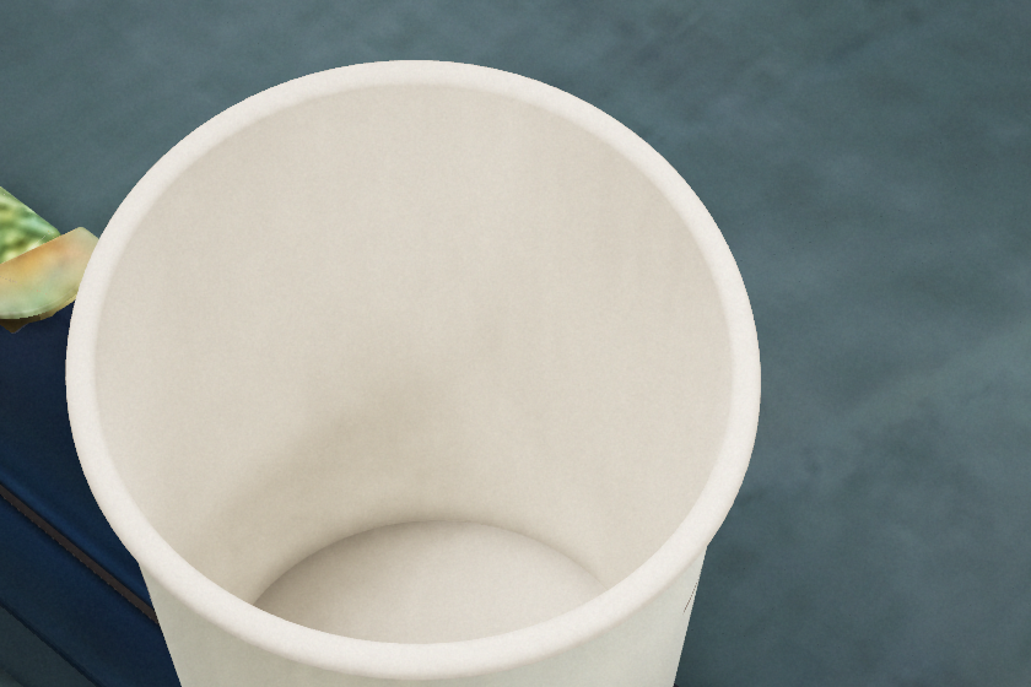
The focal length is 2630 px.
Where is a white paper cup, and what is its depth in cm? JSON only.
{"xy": [541, 341], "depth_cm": 30.4}
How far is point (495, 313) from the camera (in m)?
0.30
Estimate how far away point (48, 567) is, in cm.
33.4
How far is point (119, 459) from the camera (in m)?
0.26
